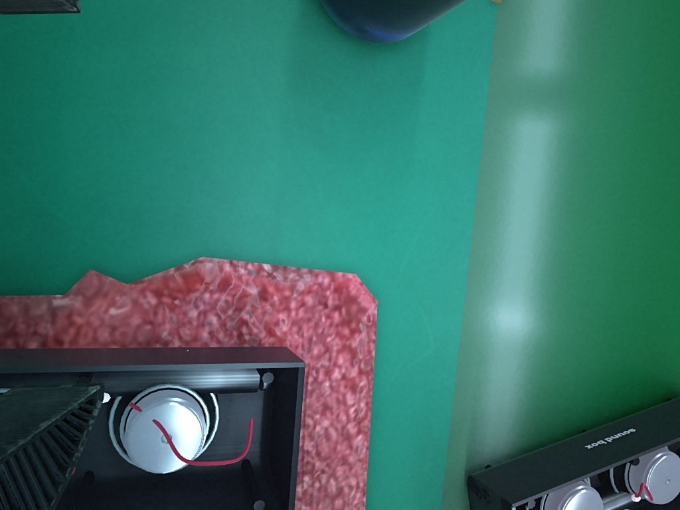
What's the z-distance of the surface at x=11, y=340 from the camera?
A. 30.4 cm B. 45.2 cm
Answer: A
What's the z-distance of the surface at x=85, y=313 from the camera?
A. 31.5 cm B. 64.8 cm
Answer: A
What's the z-distance of the surface at x=121, y=461 from the camera?
A. 32.6 cm B. 50.2 cm
Answer: A
What's the z-distance of the surface at x=669, y=481 from the camera?
A. 25.4 cm B. 42.8 cm C. 72.1 cm
Answer: B
What's the z-distance of the surface at x=8, y=469 from the camera?
A. 113.5 cm B. 25.8 cm C. 12.3 cm D. 54.1 cm
Answer: C
What's the z-distance of the surface at x=558, y=501 from the camera?
A. 40.2 cm B. 79.7 cm
Answer: A
How far is the surface at x=362, y=378 from me, looking through this camera?
A. 67.3 cm B. 37.6 cm
Answer: B
